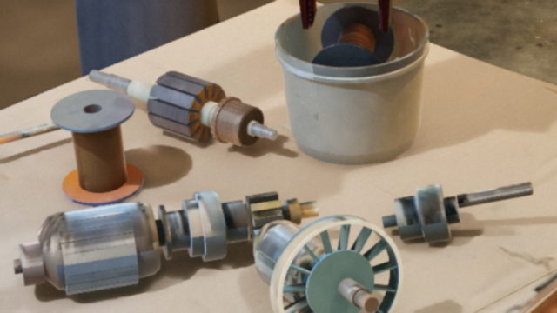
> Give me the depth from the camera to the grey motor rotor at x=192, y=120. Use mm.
1067 millimetres
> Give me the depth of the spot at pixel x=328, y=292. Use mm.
838 millimetres
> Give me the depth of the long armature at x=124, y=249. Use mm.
904 millimetres
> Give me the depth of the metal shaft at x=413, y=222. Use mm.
944 millimetres
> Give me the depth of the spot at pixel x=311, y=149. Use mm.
1052 millimetres
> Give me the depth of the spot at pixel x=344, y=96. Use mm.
1013 millimetres
